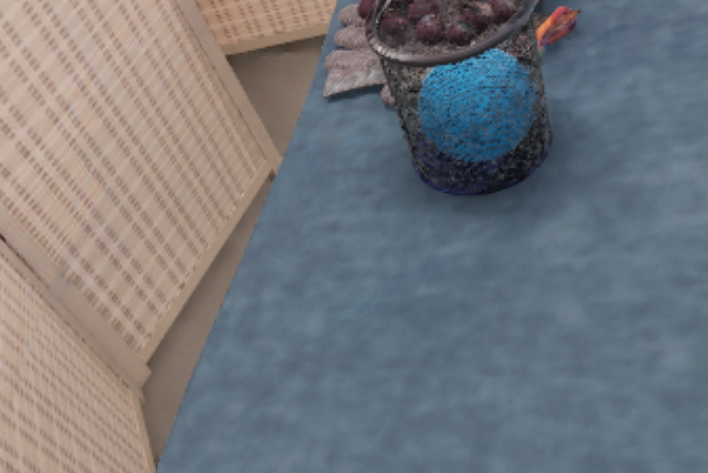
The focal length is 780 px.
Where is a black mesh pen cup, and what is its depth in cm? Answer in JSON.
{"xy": [534, 152], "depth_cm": 42.6}
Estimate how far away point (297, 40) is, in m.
1.95
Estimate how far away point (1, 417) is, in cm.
86.2
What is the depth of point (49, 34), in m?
1.14
